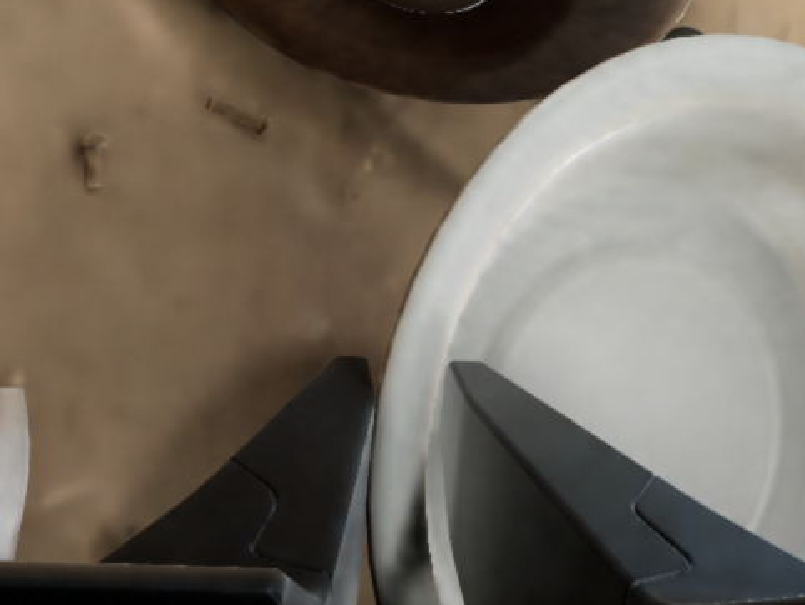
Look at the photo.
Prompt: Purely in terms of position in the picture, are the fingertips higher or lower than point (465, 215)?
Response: Lower.

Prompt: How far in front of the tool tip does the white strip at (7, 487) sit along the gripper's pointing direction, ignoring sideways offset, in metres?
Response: Approximately 0.054m.

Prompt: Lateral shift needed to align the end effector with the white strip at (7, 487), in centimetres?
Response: 7.2cm to the left.

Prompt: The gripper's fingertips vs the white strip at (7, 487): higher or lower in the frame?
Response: Higher.

